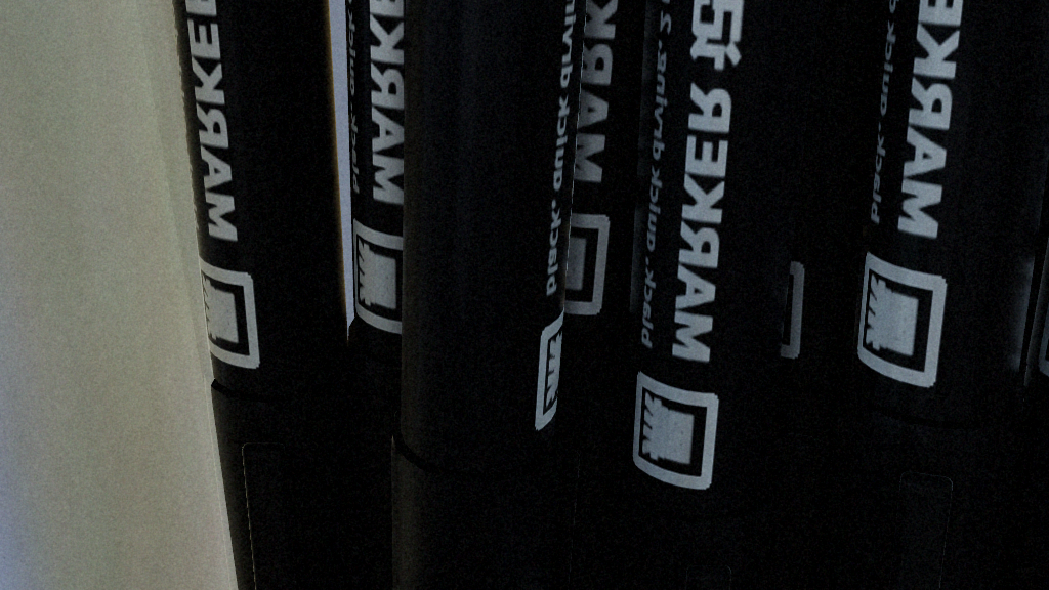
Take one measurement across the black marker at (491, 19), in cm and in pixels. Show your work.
True size ≈ 1.3 cm
Edge pixels: (405, 18), (585, 21)
Apparent size = sqrt((585 - 405)^2 + (21 - 18)^2) = 180 px
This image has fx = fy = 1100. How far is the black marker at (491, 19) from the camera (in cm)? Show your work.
Distance from the camera = focal length * true size / apparent size = 1100 * 1.3 / 180 = 7.9 cm
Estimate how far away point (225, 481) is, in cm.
10.9
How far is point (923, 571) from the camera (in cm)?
9.2
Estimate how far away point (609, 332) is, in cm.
10.2
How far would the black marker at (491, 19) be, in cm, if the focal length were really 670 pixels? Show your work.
Distance from the camera = focal length * true size / apparent size = 670 * 1.3 / 180 = 4.8 cm
